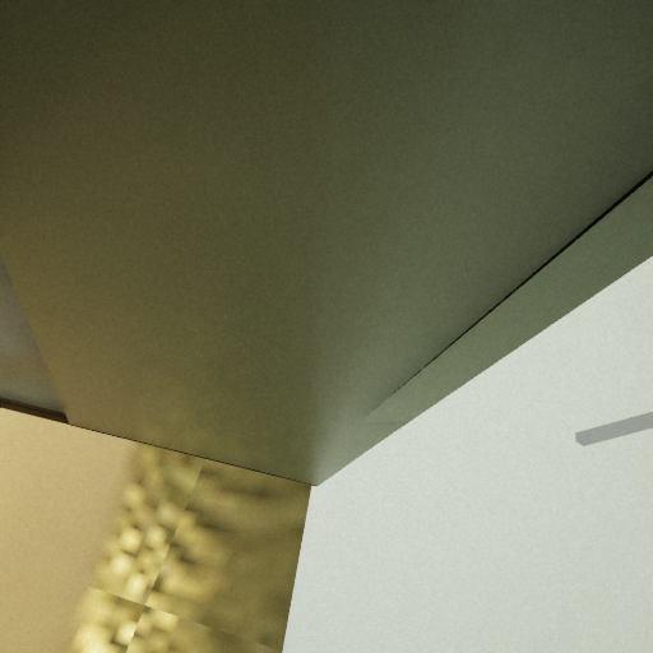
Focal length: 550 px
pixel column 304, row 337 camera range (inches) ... 54.5
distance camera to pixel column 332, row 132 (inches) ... 32.2
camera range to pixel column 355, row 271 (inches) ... 43.5
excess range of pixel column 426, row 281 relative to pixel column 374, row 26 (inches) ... 16.8
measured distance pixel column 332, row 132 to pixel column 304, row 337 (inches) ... 25.7
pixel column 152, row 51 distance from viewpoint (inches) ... 29.6
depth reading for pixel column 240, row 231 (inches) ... 41.7
